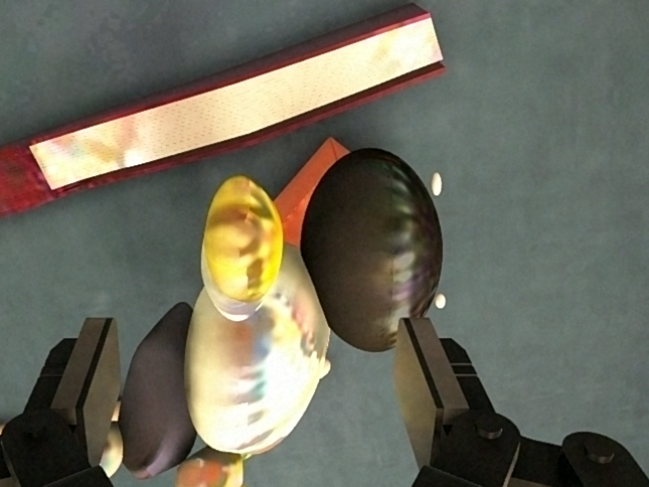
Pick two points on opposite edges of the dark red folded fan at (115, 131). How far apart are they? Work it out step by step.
Actual size ~ 3.5 cm
Endpoints: (107, 108), (130, 176)
Size in pixels = sqrt((130 - 107)**2 + (176 - 108)**2) = 72 px
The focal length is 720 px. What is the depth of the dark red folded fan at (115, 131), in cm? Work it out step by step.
Distance = focal length * actual size / size in pixels = 720 * 3.5 / 72 = 35.0 cm
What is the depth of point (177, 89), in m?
0.341
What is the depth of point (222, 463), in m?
0.267
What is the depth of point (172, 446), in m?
0.255
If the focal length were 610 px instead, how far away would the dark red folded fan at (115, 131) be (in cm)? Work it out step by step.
Distance = focal length * actual size / size in pixels = 610 * 3.5 / 72 = 29.7 cm
